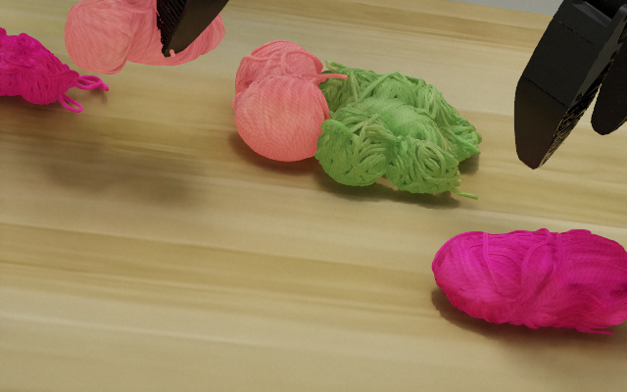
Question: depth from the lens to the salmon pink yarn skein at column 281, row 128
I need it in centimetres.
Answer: 107.8

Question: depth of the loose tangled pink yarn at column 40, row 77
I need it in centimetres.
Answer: 108.9

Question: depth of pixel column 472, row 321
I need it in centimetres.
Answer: 98.0

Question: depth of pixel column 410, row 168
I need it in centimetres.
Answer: 107.7

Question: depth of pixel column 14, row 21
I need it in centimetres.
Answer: 120.6

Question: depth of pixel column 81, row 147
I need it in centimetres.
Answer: 106.8

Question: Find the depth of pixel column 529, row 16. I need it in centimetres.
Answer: 140.4

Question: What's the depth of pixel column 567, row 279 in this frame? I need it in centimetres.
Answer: 96.9

